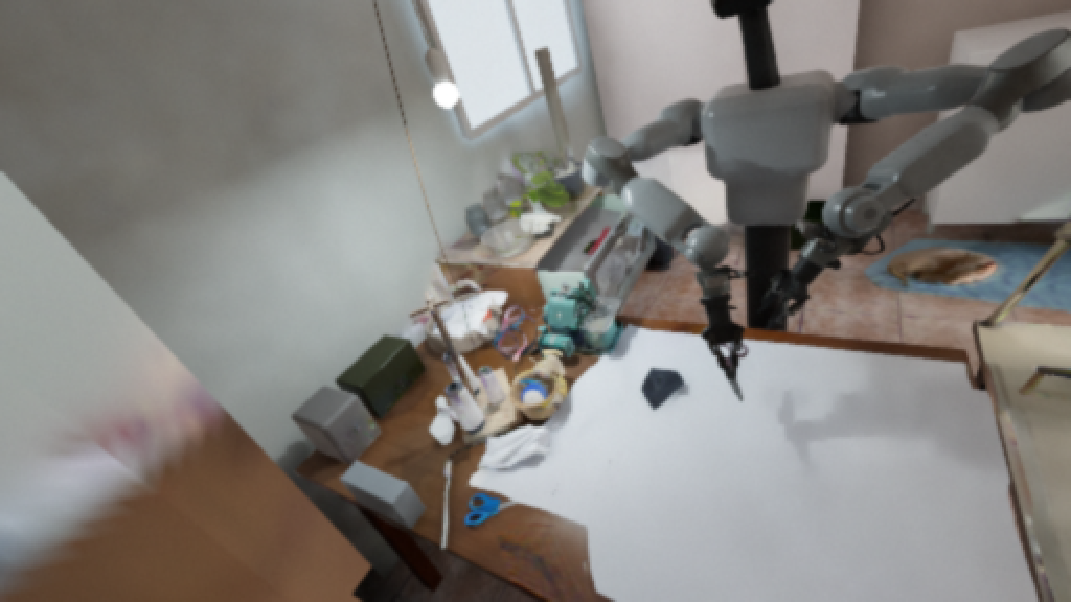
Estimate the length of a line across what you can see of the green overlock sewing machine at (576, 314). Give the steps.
Actual size ≈ 21.3 cm
Edge pixels: (576, 288), (576, 354)
Apparent size = 354 - 288 = 66 px
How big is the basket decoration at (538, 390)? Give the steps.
Actual size ≈ 16.7 cm
Edge pixels: (520, 409), (562, 367)
Apparent size = √((562 - 520)² + (409 - 367)²) = 59 px
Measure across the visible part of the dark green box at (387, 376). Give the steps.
Actual size ≈ 18.8 cm
Edge pixels: (364, 353), (403, 392)
Apparent size = √((403 - 364)² + (392 - 353)²) = 55 px
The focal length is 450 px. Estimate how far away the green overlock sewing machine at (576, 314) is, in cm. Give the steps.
Distance from the camera = focal length × actual size / apparent size = 450 × 21.3 / 66 = 145.2 cm
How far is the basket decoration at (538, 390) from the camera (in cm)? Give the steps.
Distance from the camera = focal length × actual size / apparent size = 450 × 16.7 / 59 = 127.4 cm
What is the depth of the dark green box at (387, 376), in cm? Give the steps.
Distance from the camera = focal length × actual size / apparent size = 450 × 18.8 / 55 = 153.8 cm
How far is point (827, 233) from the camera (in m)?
0.86
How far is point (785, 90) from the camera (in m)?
1.12
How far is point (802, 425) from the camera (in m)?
1.04
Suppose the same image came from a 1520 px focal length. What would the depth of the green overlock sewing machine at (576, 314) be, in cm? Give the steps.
Distance from the camera = focal length × actual size / apparent size = 1520 × 21.3 / 66 = 490.5 cm
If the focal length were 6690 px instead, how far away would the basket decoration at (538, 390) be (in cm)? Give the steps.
Distance from the camera = focal length × actual size / apparent size = 6690 × 16.7 / 59 = 1893.6 cm
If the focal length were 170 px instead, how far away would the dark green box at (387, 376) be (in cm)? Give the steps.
Distance from the camera = focal length × actual size / apparent size = 170 × 18.8 / 55 = 58.1 cm
